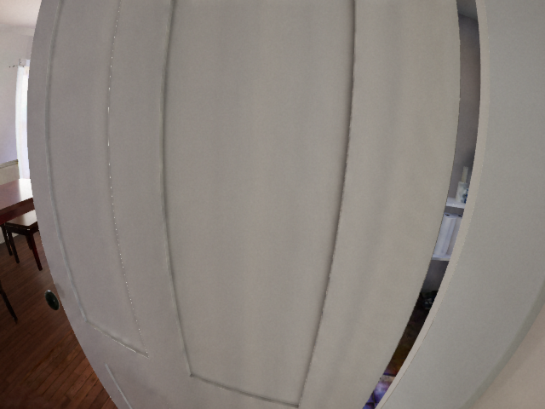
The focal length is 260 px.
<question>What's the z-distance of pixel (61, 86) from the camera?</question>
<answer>Maybe 13.0 inches.</answer>
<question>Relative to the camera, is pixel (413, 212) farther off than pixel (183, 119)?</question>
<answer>No.</answer>
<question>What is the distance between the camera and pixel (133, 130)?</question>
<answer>Approximately 11.8 inches.</answer>
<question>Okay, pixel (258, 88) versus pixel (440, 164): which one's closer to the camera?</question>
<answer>I'd say pixel (440, 164).</answer>
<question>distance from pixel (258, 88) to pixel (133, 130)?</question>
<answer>The distance is about 7.0 inches.</answer>
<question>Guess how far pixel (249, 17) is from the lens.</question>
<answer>Depth: 9.2 inches.</answer>
